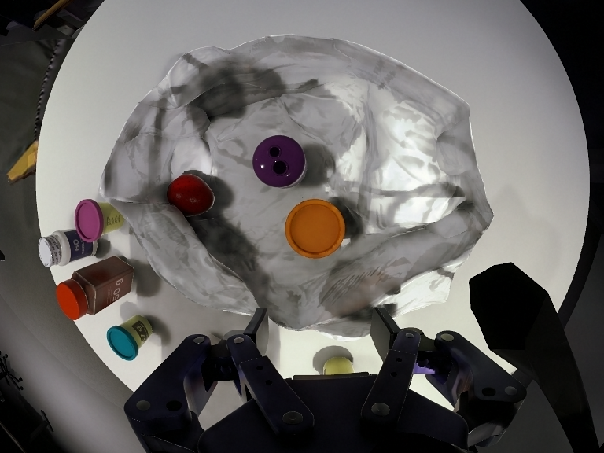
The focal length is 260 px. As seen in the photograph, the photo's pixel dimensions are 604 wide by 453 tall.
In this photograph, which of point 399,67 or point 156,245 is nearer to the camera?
point 399,67

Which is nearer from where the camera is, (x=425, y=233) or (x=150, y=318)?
(x=425, y=233)

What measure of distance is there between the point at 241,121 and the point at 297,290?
0.179m

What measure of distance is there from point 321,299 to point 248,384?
0.481 ft

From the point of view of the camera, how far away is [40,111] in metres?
0.476

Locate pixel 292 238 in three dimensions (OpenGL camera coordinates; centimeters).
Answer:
(-0.8, -1.0, -21.7)

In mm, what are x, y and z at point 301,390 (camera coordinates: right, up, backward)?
(0, -58, -78)

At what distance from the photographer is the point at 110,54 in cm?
24.3

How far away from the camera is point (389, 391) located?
0.068m

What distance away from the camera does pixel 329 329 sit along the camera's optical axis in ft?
0.665

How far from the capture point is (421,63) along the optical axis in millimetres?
238

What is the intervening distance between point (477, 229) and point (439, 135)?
8.4cm

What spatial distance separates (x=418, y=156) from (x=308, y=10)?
224 mm

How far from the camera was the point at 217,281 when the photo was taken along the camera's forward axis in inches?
8.59

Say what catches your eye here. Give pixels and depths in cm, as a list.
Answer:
- purple container (285, 165): 20.0 cm
- teal lidded container (139, 333): 26.7 cm
- brown bottle (96, 289): 21.0 cm
- red toy fruit (188, 194): 22.5 cm

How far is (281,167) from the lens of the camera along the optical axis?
0.659 ft

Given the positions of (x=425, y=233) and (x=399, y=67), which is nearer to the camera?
(x=399, y=67)

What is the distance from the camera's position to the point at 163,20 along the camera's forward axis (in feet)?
0.772
